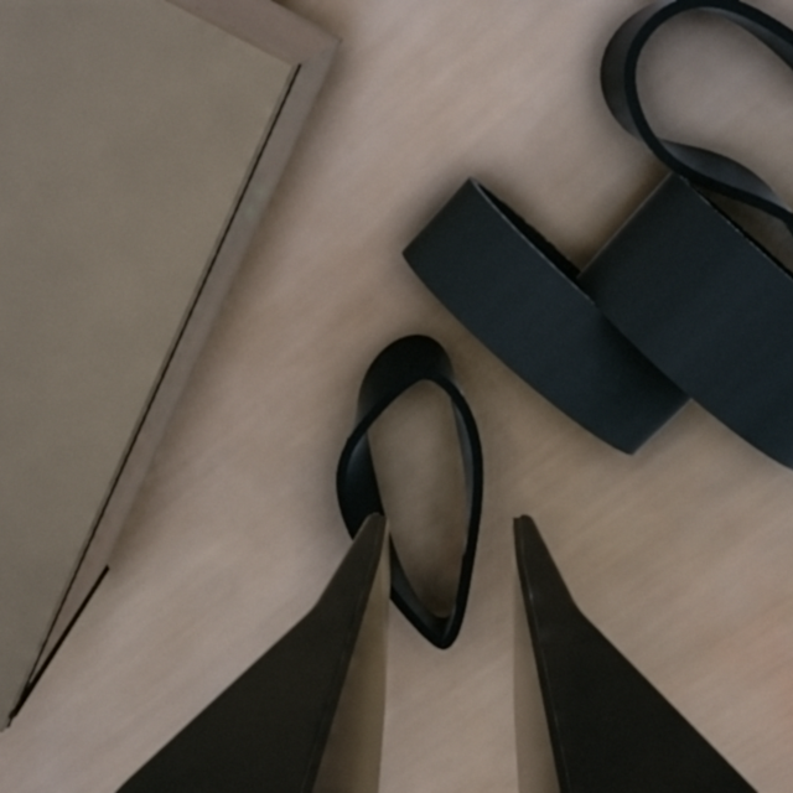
The spot at (616, 115) lies roughly 3 inches from the fingertips.
The gripper's remaining advance to be level with the black rubber band at (389, 378) is 1 inch.
Relative to my fingers, the black rubber band at (389, 378) is on my left.
